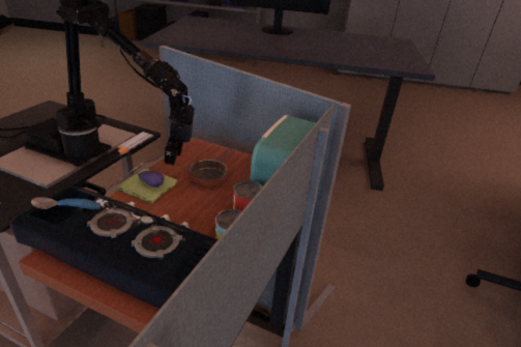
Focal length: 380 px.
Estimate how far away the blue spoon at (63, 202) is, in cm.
76.0
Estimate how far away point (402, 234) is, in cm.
195.6
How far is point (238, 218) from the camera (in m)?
0.540
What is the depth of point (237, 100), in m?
1.147
